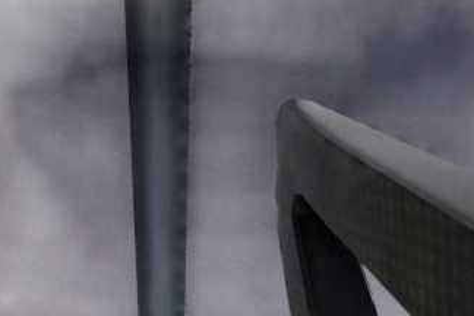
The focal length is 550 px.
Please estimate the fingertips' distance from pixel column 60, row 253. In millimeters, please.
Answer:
About 42mm.
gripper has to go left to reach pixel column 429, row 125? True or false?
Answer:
false
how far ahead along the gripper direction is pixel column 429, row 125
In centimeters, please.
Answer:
About 1.0cm, forward only.
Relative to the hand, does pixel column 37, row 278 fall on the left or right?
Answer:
Easy: left.
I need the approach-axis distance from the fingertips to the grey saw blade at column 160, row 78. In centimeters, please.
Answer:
Around 0.9cm to go.
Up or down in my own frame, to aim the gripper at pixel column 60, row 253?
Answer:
Go down.
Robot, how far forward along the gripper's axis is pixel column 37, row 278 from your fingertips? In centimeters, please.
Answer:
That'd be 1.1cm.
